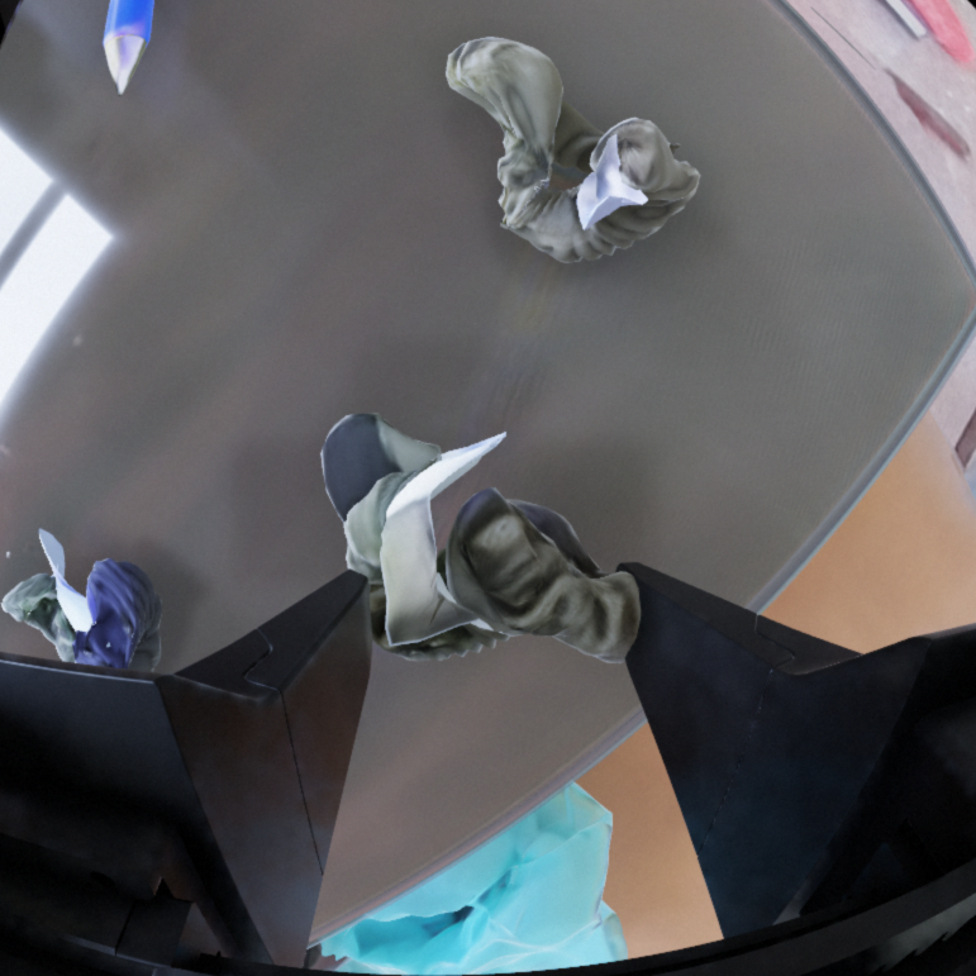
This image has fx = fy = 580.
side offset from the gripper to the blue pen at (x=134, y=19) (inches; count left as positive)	+3
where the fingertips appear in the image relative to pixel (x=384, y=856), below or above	above
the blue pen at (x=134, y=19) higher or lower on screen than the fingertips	higher
